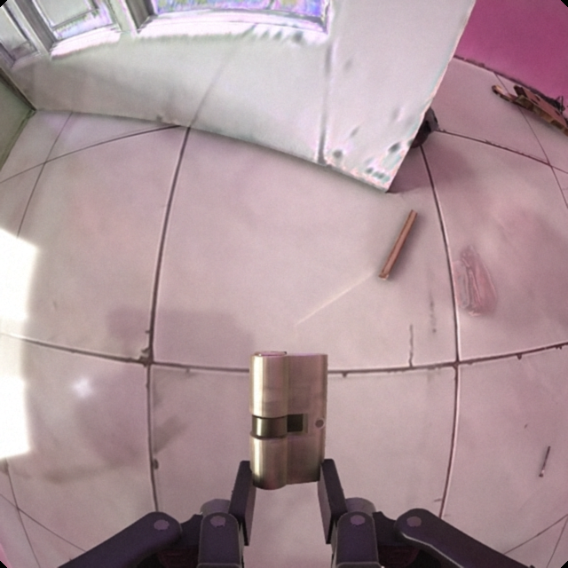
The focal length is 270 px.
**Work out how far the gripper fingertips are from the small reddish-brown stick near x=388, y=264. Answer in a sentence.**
From the fingertips, the distance to the small reddish-brown stick comes to 19.9 cm.

